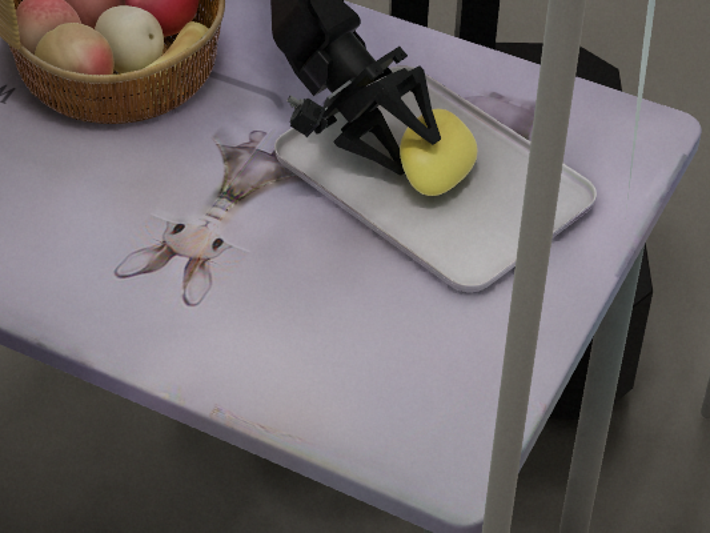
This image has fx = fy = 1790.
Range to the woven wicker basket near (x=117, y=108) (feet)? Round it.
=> 6 feet
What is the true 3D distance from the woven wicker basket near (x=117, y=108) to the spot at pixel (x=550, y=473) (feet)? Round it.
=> 3 feet
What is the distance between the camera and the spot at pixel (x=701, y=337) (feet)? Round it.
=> 9 feet
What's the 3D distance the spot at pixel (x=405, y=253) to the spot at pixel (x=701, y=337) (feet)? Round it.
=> 3 feet
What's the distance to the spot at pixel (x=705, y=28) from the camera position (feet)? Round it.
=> 11 feet
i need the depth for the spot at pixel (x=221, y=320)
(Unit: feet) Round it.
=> 6 feet
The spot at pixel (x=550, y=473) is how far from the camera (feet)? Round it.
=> 8 feet
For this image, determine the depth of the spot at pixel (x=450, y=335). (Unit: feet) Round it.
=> 6 feet
